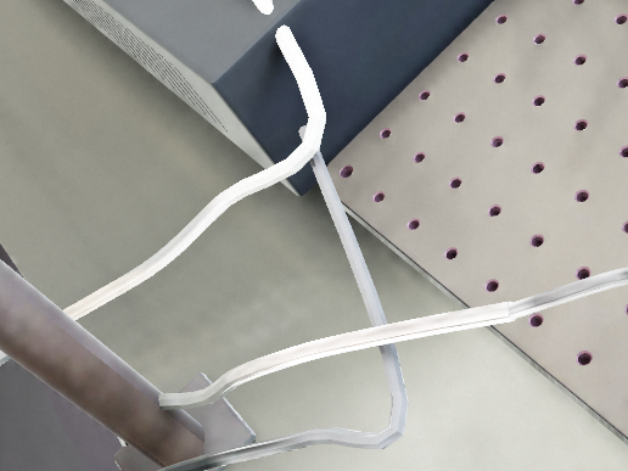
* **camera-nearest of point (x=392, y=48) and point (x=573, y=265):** point (x=573, y=265)
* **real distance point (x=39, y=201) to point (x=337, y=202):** 24.5cm
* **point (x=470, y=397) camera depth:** 43.3cm
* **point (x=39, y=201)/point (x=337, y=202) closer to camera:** point (x=337, y=202)
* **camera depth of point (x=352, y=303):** 48.4cm
